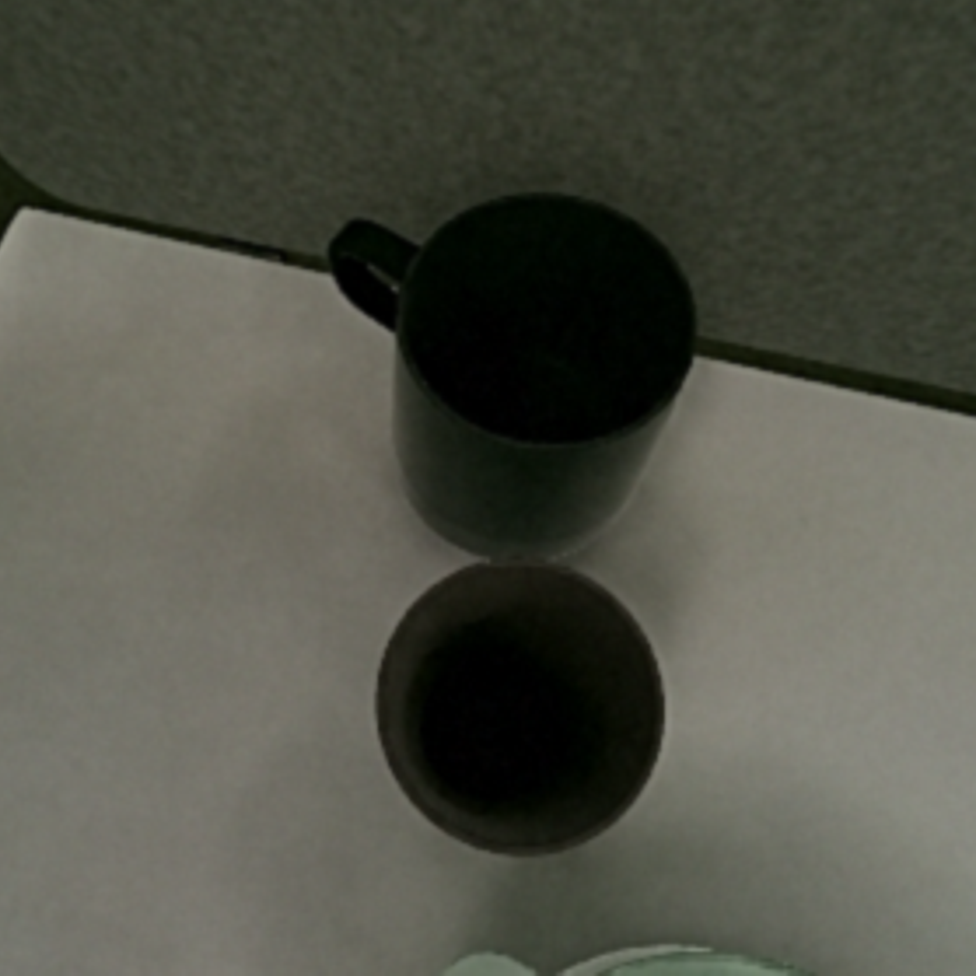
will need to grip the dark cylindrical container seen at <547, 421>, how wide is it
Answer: 11.5 cm
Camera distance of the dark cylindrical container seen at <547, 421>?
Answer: 39.0 cm
